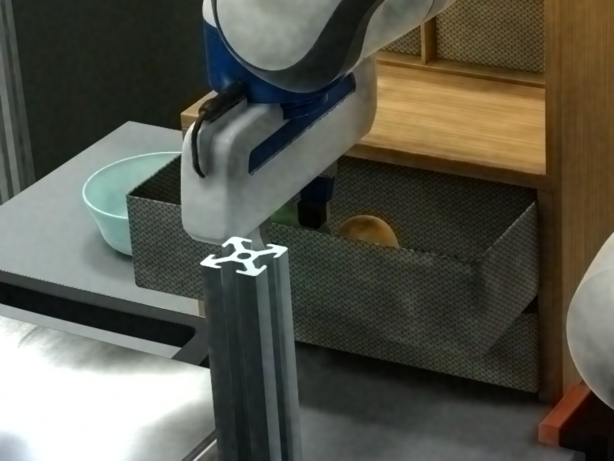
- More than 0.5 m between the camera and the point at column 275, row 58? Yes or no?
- yes
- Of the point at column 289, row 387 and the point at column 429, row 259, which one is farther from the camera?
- the point at column 429, row 259
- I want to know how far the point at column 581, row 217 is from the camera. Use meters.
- roughly 1.44 m
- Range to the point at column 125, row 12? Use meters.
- roughly 2.12 m
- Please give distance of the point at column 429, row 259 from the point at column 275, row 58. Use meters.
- roughly 0.25 m
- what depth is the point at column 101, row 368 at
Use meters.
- roughly 1.13 m
